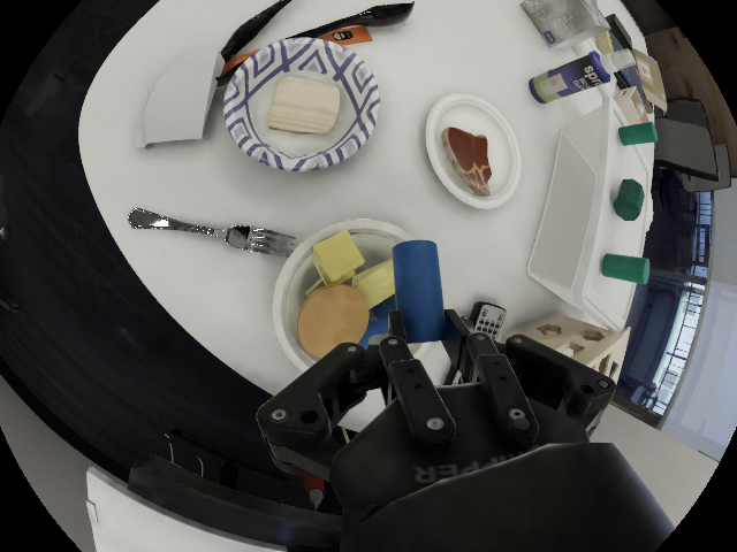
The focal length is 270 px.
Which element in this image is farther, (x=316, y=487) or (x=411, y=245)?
(x=316, y=487)

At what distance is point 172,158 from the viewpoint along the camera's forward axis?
21.4 cm

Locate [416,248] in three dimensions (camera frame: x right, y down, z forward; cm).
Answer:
(2.8, -1.6, 15.9)

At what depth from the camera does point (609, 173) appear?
235 millimetres

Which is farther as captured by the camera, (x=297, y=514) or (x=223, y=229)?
(x=223, y=229)

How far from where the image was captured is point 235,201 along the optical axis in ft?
0.795

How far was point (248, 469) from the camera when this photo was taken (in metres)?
0.984

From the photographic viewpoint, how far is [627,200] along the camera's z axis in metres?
0.217

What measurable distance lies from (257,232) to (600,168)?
1.364 feet

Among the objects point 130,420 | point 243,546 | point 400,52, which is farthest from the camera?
point 130,420

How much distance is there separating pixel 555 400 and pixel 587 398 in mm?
29

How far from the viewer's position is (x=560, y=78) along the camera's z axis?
25.8 centimetres

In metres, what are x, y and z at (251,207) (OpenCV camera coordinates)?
(-0.115, -0.068, 0.248)

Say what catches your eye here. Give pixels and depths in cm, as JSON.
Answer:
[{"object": "blue cylinder", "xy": [416, 288], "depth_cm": 15.5}, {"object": "blue spray bottle", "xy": [585, 78], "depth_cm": 22.3}, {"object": "green cylinder", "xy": [625, 271], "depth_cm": 21.2}, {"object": "white small plate", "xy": [469, 107], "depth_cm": 28.7}, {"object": "patterned paper bowl", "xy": [259, 73], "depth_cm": 20.4}, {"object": "chair", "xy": [656, 160], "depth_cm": 60.2}]

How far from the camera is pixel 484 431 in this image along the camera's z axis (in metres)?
0.067

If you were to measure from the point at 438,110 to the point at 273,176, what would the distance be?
0.197m

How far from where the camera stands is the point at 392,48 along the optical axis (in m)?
0.257

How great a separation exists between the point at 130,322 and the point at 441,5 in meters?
1.374
